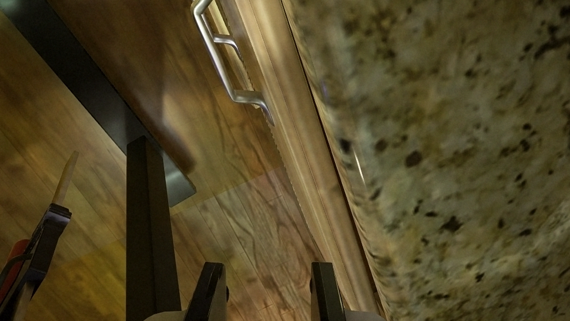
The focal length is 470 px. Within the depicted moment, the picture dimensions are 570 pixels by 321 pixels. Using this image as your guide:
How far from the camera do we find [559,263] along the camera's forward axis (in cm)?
30.7

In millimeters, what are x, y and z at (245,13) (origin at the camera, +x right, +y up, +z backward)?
(-19, 71, -227)

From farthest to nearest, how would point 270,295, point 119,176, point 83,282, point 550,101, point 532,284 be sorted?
point 270,295
point 83,282
point 119,176
point 532,284
point 550,101

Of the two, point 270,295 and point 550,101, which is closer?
point 550,101

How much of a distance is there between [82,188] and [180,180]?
0.817 feet

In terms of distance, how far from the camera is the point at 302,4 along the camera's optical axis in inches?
6.93

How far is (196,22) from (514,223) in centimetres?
22.1

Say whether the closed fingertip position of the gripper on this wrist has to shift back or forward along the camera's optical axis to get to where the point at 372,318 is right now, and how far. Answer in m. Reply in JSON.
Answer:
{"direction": "back", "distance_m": 0.032}

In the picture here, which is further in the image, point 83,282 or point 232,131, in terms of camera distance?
point 83,282

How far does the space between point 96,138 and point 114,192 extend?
158mm

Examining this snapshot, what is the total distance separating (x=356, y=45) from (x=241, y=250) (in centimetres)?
127.3

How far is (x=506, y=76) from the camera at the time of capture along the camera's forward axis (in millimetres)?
217

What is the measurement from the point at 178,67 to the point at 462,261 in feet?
3.006

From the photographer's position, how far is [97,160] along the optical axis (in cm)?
113.9

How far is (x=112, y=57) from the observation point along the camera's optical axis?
1027mm

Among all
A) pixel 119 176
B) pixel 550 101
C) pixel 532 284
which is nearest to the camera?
pixel 550 101

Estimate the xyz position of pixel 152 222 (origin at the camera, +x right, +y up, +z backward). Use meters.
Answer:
(-0.225, -0.105, -0.798)

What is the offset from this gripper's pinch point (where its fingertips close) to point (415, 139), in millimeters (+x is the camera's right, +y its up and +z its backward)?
(67, 53, -61)

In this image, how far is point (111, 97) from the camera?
0.994 meters

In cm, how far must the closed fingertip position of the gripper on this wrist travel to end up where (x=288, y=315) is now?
153.6

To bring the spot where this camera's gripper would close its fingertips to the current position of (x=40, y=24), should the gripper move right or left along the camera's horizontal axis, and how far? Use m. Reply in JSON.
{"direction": "left", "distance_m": 0.457}

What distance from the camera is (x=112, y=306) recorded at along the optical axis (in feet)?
4.534

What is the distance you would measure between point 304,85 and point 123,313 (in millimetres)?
1354

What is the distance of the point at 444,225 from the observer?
0.257 meters

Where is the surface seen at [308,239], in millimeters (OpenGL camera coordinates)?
(72, -245, -1463)

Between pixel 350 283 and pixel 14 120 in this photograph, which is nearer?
pixel 350 283

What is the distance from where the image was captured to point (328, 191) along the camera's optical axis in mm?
289
